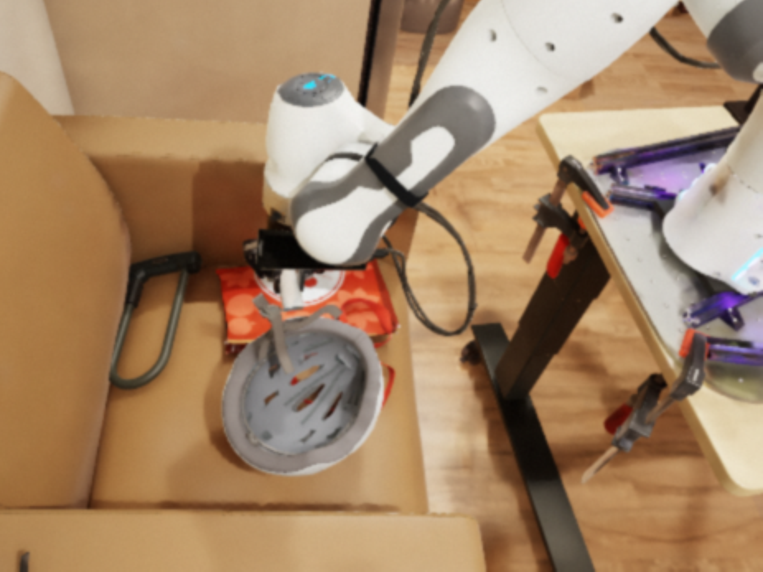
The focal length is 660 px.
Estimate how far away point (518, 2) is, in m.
0.499
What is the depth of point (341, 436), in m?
0.955
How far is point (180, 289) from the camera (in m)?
1.176
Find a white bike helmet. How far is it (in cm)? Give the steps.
Location: (308, 439)
Edges: (278, 474), (332, 305)
Size in the image = sqrt((332 - 278)**2 + (474 - 305)**2) = 177 px
Physical size ~ 24.1 cm
Distance from the camera = focal length * physical size / size in the image = 660 * 24.1 / 177 = 89.9 cm
